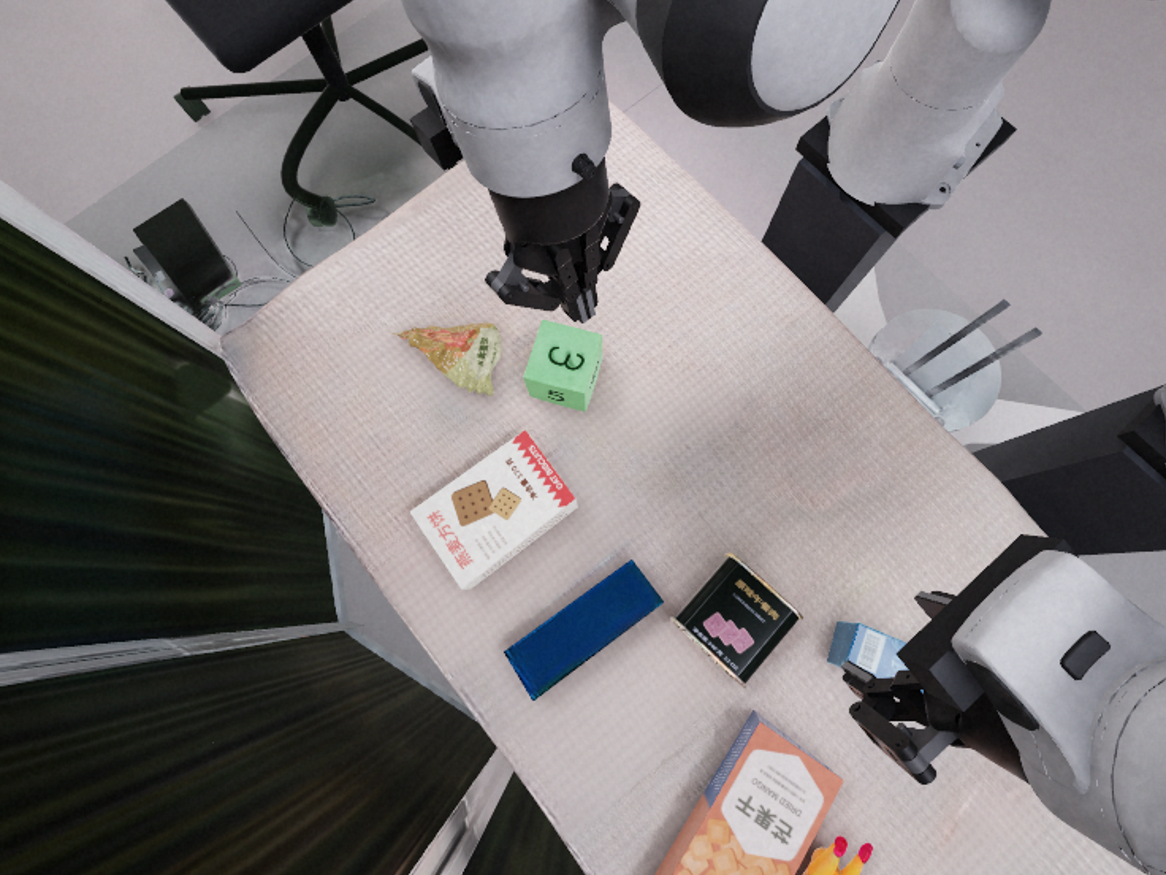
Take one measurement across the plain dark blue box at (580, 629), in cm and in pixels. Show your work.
Real span: about 16.1 cm
Endpoints: (518, 676), (647, 579)
Span in the image = sqrt((647 - 518)^2 + (676 - 579)^2) = 161 px
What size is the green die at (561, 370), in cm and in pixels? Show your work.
Real span: about 9.2 cm
Endpoints: (552, 402), (574, 326)
Span in the image = sqrt((574 - 552)^2 + (402 - 326)^2) = 79 px
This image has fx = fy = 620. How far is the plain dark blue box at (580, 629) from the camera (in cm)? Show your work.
Depth = focal length * real span / span in the image = 620 * 16.1 / 161 = 62.0 cm
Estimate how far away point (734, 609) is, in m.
0.616
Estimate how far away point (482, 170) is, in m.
0.339
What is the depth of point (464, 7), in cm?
25.2
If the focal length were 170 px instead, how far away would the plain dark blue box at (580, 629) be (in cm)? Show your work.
Depth = focal length * real span / span in the image = 170 * 16.1 / 161 = 17.0 cm
